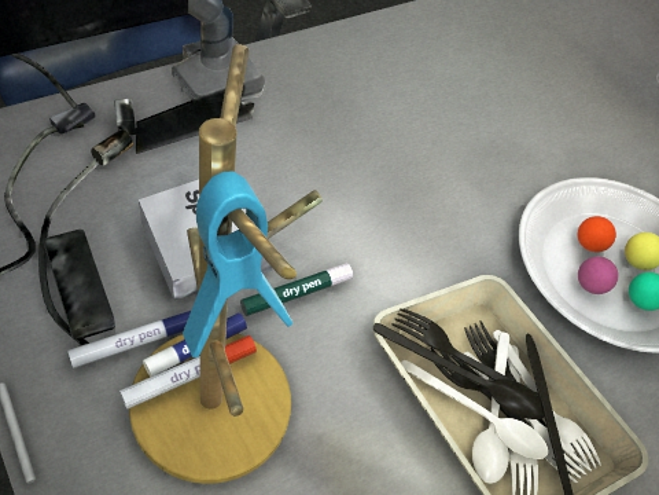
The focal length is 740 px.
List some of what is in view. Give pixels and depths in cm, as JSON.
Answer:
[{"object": "orange-red ball", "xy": [592, 235], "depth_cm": 79.3}, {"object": "wooden mug tree", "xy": [203, 426], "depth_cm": 62.8}, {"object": "white plastic spoon", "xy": [490, 462], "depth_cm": 63.8}, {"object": "marker", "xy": [158, 359], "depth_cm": 64.0}]

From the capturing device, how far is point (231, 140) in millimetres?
377

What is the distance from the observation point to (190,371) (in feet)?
2.096

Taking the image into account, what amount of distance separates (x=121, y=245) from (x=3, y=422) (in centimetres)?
20.6

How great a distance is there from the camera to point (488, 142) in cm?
90.5

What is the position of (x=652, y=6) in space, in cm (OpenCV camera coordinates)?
(48.8, -36.4, 113.0)

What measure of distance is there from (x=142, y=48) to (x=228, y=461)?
0.830m

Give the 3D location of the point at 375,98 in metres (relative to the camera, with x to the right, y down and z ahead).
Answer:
(0.057, -0.186, 0.924)

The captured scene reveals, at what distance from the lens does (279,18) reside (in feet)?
3.903

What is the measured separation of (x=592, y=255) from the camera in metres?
0.819

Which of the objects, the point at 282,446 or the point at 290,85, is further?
the point at 290,85

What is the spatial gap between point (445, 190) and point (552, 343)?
8.89 inches

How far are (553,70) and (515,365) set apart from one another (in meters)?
0.473

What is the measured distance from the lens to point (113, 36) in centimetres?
119.2

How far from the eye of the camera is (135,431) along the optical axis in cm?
61.8

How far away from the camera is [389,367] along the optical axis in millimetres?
704

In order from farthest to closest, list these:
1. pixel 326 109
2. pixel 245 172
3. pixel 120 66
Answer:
1. pixel 120 66
2. pixel 326 109
3. pixel 245 172

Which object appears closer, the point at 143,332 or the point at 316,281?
the point at 143,332
